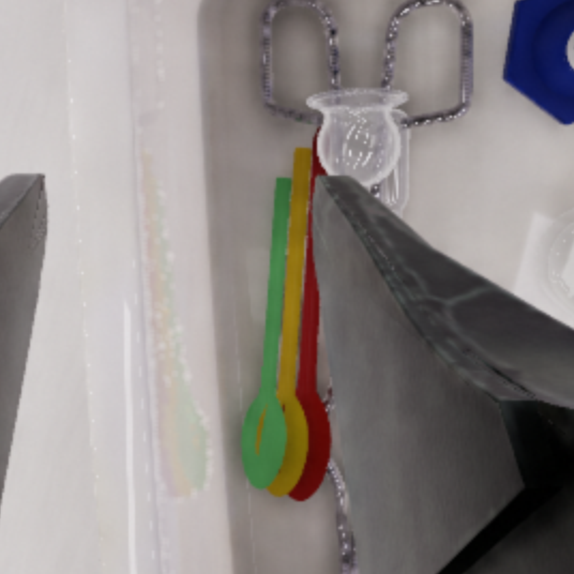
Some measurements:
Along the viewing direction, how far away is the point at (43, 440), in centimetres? 39.3 centimetres
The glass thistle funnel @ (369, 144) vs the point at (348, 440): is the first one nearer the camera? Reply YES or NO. NO
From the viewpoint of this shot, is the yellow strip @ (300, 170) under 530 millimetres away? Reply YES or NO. YES
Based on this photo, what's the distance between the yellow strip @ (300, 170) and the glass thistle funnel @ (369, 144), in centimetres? 4.6 centimetres
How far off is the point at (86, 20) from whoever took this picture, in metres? 0.178 metres
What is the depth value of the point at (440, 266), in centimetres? 10.7 centimetres
